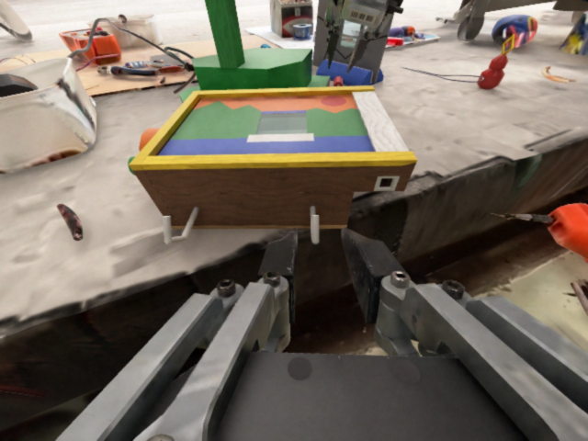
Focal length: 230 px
What lateral and vertical jog brings the TCP onto the line toward the surface at (327, 101)? Report lengths in centimeters.
To line the gripper up with the surface at (327, 101), it should move 1.3cm right and 8.4cm up.

In the direction the gripper is pointing, how far off is the yellow-rimmed brown box seen at (329, 194)? Report lengths in centimeters.
The approach depth from the fingertips to the yellow-rimmed brown box seen at (329, 194) is about 3.1cm.

What's the sideways correction so the jaws line up with the yellow-rimmed brown box seen at (329, 194)? Report lengths in centimeters.
Laterally, the yellow-rimmed brown box seen at (329, 194) lies away from the gripper tips by 0.9cm right.

Is the surface at (28, 102) less than 10cm away from the gripper tips or not?
no

Work out how far the gripper fingertips are from the surface at (196, 180). Report lengths in centimeters.
Distance from the fingertips to the surface at (196, 180): 8.9cm.

What's the distance to the surface at (327, 101) from the camera position? Report lengths in centimeters.
The surface at (327, 101) has a depth from the camera of 21.5cm.

